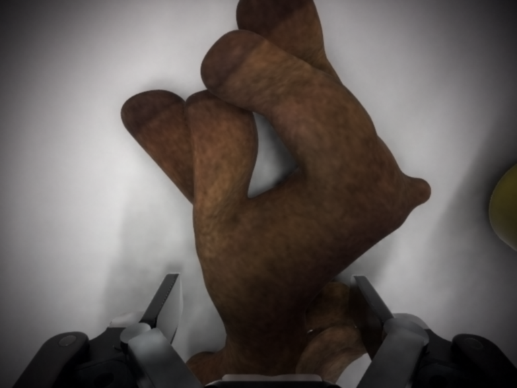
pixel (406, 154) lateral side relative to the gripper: right
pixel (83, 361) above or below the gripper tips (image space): below
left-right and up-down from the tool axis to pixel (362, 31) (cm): right 4.6, up 12.5
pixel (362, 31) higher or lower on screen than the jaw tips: higher
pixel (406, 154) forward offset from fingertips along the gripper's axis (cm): 0.9
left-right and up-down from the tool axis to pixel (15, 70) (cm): left 12.5, up 10.8
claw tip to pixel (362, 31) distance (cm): 13.4
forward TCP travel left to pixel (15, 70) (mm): 12
